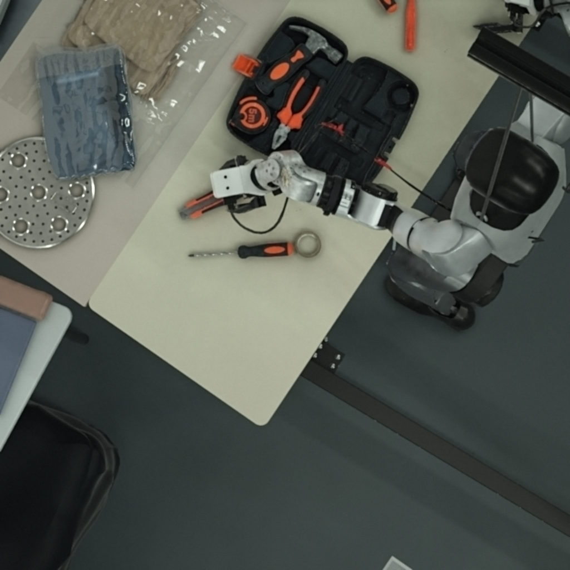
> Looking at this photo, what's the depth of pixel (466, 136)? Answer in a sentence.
As far as I can tell, pixel (466, 136) is 4.12 meters from the camera.
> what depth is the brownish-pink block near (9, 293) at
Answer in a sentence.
Seen from the camera, the brownish-pink block near (9, 293) lies at a depth of 3.96 meters.
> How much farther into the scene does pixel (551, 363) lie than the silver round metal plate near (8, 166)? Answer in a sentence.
Pixel (551, 363) is more remote from the camera than the silver round metal plate near (8, 166) by 0.72 meters.
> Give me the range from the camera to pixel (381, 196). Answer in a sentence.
From the viewpoint of this photo, pixel (381, 196) is 3.62 meters away.
